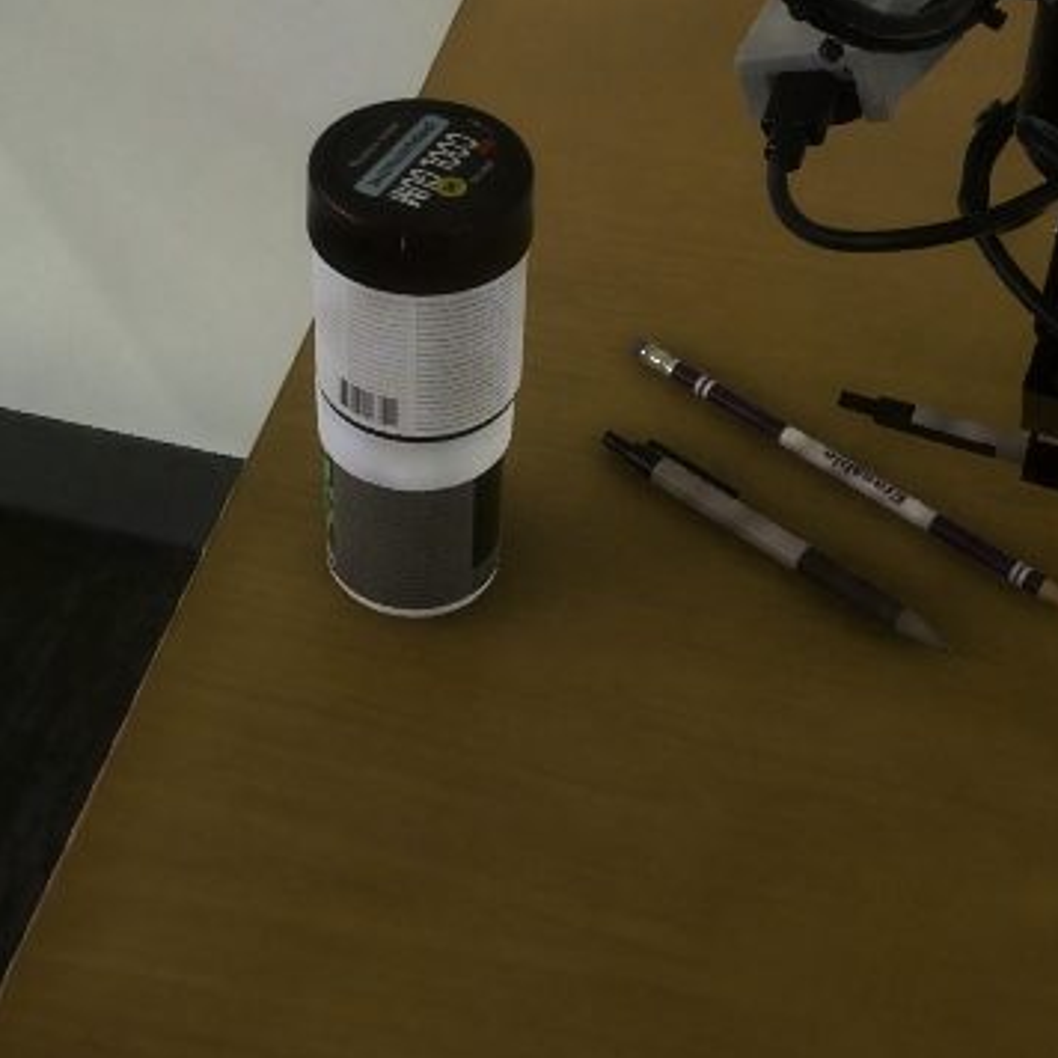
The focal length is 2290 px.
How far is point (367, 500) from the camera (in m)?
0.700
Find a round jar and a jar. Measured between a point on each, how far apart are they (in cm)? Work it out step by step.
Round jar: pixel (381, 548), depth ≈ 71.0 cm
Jar: pixel (423, 358), depth ≈ 64.8 cm
Gap in the image plane ≈ 5.9 cm
Depth gap = 71.0 - 64.8 = 6.2 cm
Straight-line distance = sqrt(gap in the image plane^2 + depth gap^2) = sqrt(5.9^2 + 6.2^2) = 8.6 cm
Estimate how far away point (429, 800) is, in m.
0.678
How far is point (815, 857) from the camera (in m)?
0.667
